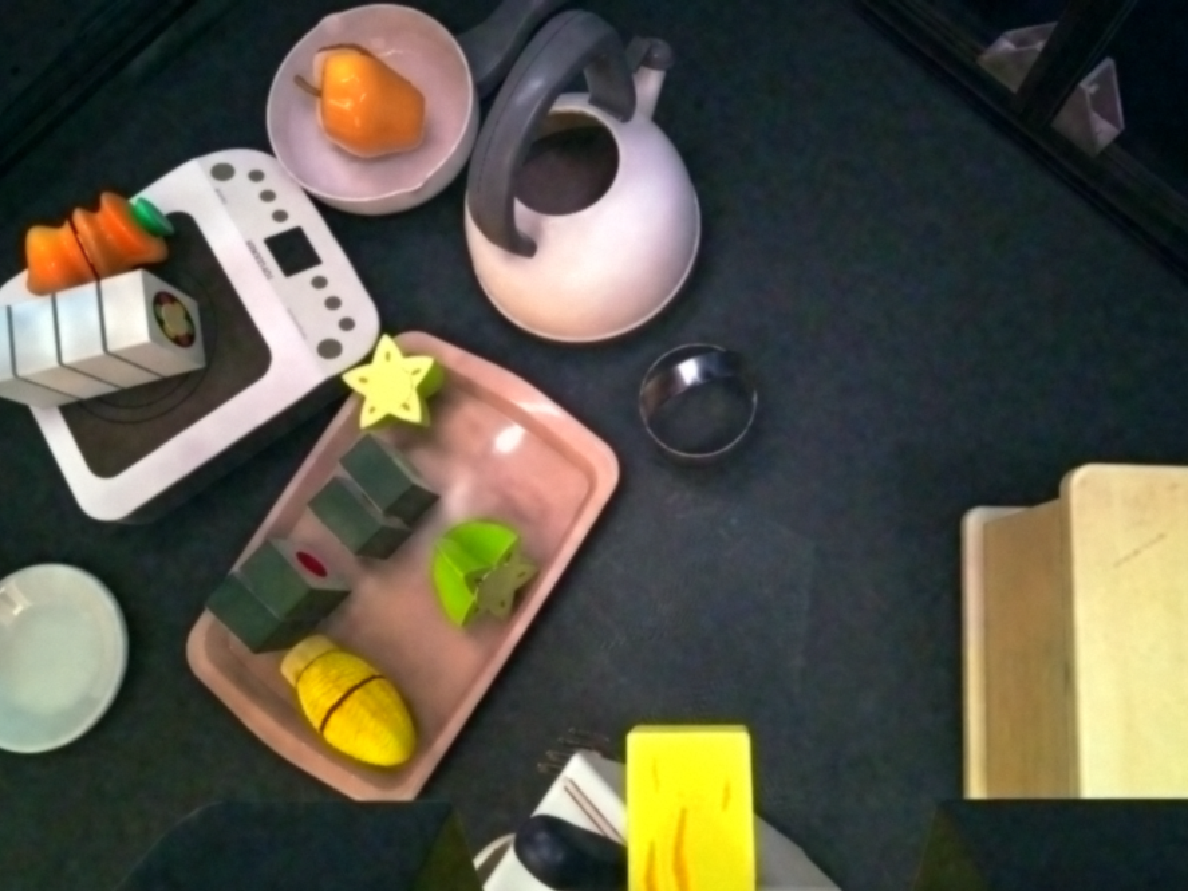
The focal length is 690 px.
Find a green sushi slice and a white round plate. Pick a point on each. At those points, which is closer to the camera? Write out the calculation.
Green sushi slice: pixel (277, 570), depth ~ 33.1 cm
White round plate: pixel (54, 645), depth ~ 37.8 cm
Compare the depths: 33.1 < 37.8
Answer: green sushi slice
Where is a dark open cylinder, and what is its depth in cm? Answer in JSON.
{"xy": [686, 375], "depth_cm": 29.2}
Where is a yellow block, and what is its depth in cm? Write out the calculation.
Pixel: (705, 848)
Edges: (628, 837), (753, 835)
Size in pixels = sqrt((753 - 628)**2 + (837 - 835)**2) = 125 px
True size ~ 2.5 cm
Distance = focal length * true size / size in pixels = 690 * 2.5 / 125 = 13.8 cm
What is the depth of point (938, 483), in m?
0.348
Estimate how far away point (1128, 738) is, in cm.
22.2
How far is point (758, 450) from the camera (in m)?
0.359
